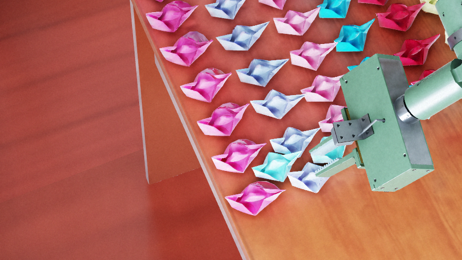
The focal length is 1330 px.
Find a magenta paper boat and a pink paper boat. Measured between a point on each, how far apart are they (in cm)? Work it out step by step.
Magenta paper boat: pixel (231, 161), depth ≈ 177.1 cm
Pink paper boat: pixel (321, 85), depth ≈ 182.2 cm
Gap in the image plane ≈ 16.0 cm
Depth gap = 182.2 - 177.1 = 5.1 cm
Distance = sqrt(gap in the image plane^2 + depth gap^2) = sqrt(16.0^2 + 5.1^2) = 16.8 cm
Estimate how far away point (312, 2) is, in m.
1.927
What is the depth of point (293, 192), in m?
1.759
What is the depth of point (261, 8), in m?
1.918
